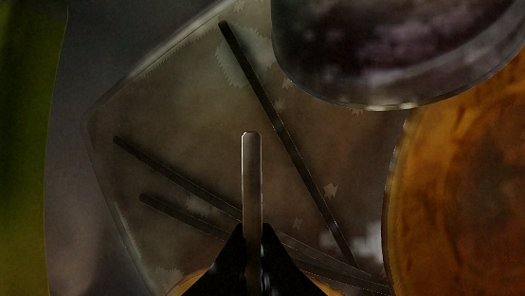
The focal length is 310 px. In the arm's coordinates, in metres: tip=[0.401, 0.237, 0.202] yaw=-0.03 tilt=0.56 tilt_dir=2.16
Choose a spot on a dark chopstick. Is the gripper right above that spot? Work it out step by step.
Dark chopstick: at (299, 167)
Spot straight below the gripper: (306, 187)
Offset right in the image ≈ -0.004 m
Offset up in the image ≈ 0.014 m
Image right, in the arm's axes = (cos(yaw), sin(yaw)) = (cos(-0.03), sin(-0.03)) = (1.000, -0.030)
Image up, in the arm's axes = (-sin(yaw), cos(yaw)) = (0.030, 1.000)
Move = offset right × image right + offset up × image up = -0.004 × (1.000, -0.030) + 0.014 × (0.030, 1.000) = (-0.004, 0.014) m
New position = tip + move = (0.401, 0.237) + (-0.004, 0.014) = (0.397, 0.251) m
Distance to move = √((-0.004)² + 0.014²) = 0.015 m
Lined up (within 0.02 m)? 0.015 < 0.02, so yes
